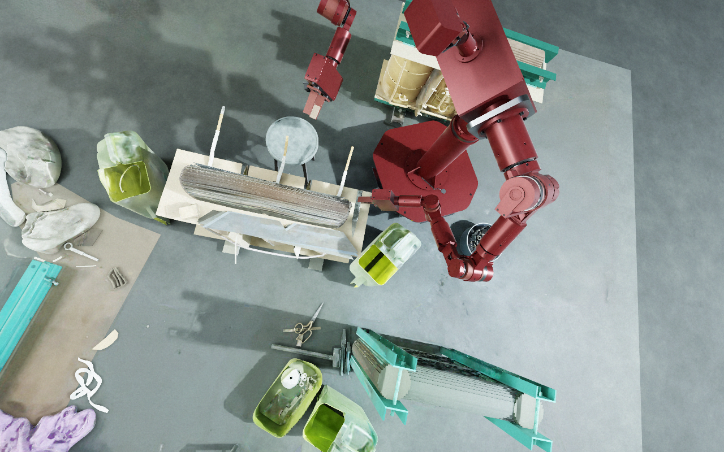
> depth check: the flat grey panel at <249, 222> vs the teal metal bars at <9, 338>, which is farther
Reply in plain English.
The teal metal bars, I'd say.
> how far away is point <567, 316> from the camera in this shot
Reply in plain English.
It's 2.01 meters away.
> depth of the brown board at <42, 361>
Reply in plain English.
1.51 meters, roughly.
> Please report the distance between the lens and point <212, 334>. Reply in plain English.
Approximately 1.65 meters.
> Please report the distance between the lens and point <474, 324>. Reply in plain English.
I'd estimate 1.90 meters.
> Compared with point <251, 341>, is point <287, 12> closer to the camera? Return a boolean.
False
